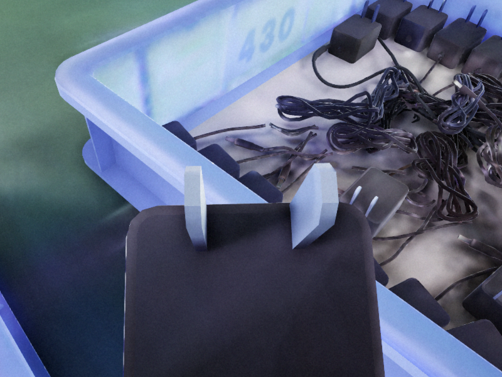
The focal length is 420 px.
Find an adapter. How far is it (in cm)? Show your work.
Location: (215, 340)
Opposite edges: (123, 356), (383, 356)
Size in pixels = 383 - 123 = 260 px
Actual size ~ 3.3 cm
Depth = focal length * actual size / size in pixels = 420 * 3.3 / 260 = 5.3 cm
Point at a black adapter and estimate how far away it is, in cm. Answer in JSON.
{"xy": [425, 20], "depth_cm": 44.2}
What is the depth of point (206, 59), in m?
0.36
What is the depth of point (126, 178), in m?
0.32
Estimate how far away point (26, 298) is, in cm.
27.7
